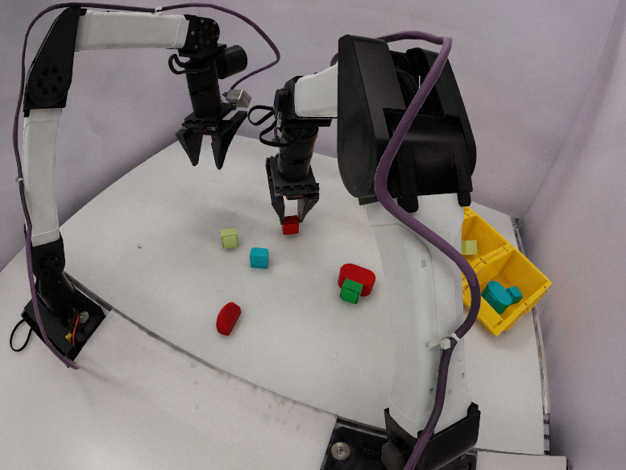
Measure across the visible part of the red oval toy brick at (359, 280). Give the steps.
Actual span ≈ 6.2 cm
Edge pixels: (339, 272), (372, 286)
Apparent span = √((372 − 339)² + (286 − 272)²) = 36 px
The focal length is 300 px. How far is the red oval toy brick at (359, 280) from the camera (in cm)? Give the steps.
Depth = focal length × actual span / apparent span = 300 × 6.2 / 36 = 51.7 cm
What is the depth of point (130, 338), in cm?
36.7
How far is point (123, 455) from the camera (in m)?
0.246
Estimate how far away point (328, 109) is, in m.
0.291
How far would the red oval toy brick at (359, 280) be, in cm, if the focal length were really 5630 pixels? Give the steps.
Depth = focal length × actual span / apparent span = 5630 × 6.2 / 36 = 969.6 cm
